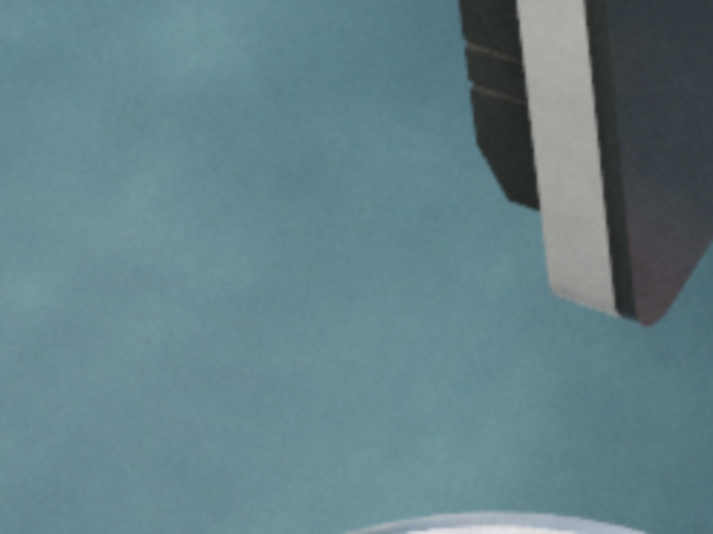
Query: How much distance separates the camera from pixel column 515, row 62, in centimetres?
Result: About 37.6cm.
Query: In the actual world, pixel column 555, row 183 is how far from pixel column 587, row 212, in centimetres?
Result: About 0.3cm.
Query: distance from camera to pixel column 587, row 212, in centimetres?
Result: About 37.7cm.
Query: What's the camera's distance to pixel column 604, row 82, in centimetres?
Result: About 36.6cm.
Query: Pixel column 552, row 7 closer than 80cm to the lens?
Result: Yes.
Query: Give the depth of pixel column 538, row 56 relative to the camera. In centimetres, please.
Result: About 36.7cm.
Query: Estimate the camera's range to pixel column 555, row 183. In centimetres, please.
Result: About 37.7cm.
